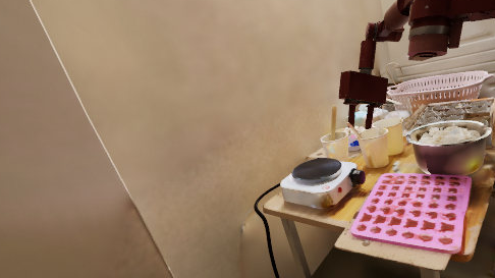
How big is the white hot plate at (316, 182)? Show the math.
True span ≈ 19.5 cm
Endpoints: (281, 183), (364, 183)
Span in the image = 364 − 281 = 83 px
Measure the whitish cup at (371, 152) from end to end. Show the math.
True span ≈ 11.2 cm
Endpoints: (371, 128), (372, 167)
Span in the image = √((372 − 371)² + (167 − 128)²) = 39 px
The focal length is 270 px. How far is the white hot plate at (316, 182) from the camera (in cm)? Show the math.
Distance from the camera = focal length × true span ÷ span in the image = 270 × 19.5 ÷ 83 = 63.4 cm
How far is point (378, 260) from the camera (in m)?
0.750
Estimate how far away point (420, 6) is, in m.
0.472
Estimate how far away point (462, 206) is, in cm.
45.2
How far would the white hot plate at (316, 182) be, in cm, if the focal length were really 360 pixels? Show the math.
Distance from the camera = focal length × true span ÷ span in the image = 360 × 19.5 ÷ 83 = 84.6 cm
